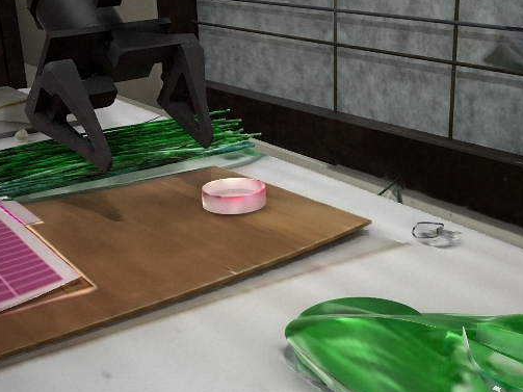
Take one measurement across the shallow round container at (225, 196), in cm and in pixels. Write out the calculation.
True size ≈ 5.2 cm
Edge pixels: (201, 196), (266, 196)
Size in the image = 266 - 201 = 65 px
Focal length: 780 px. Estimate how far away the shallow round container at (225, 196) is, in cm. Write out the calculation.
Depth = focal length × true size / size in the image = 780 × 5.2 / 65 = 62.4 cm
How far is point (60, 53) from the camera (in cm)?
57.1
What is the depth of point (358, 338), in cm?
38.7
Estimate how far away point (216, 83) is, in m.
1.959
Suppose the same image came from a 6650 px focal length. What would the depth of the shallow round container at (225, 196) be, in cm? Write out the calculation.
Depth = focal length × true size / size in the image = 6650 × 5.2 / 65 = 532.0 cm
